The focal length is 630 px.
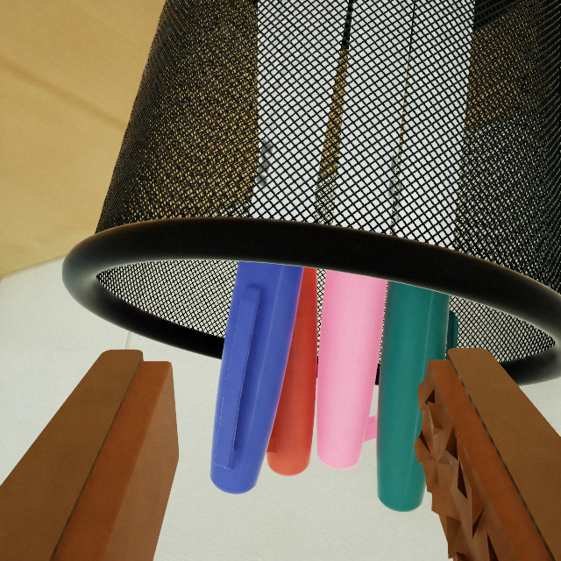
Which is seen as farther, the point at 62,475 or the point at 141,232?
the point at 141,232

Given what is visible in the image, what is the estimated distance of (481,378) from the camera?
60 millimetres

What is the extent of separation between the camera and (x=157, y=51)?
10.6cm

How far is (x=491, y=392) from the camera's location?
0.057 metres

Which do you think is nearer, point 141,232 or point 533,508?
point 533,508

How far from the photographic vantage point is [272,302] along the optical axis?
0.123 meters

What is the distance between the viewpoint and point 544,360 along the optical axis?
0.363ft

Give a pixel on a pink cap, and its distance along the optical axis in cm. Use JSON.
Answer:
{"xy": [344, 365], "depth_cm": 13.8}

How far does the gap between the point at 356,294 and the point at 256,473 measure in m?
0.043

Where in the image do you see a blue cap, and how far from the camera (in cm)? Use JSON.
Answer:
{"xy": [242, 389], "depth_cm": 12.7}

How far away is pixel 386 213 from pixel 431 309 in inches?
0.86

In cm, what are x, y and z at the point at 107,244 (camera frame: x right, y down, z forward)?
(-2.3, -0.5, 8.4)

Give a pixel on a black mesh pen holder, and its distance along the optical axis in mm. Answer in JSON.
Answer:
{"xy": [525, 301], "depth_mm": 77}

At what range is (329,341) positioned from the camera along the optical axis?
0.456 feet

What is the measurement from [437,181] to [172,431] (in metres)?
0.081

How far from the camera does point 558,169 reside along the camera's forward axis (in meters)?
0.097

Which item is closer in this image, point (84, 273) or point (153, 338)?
point (84, 273)

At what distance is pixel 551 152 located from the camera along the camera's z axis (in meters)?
0.095

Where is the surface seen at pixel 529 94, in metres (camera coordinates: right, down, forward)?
(0.037, -0.027, 0.093)
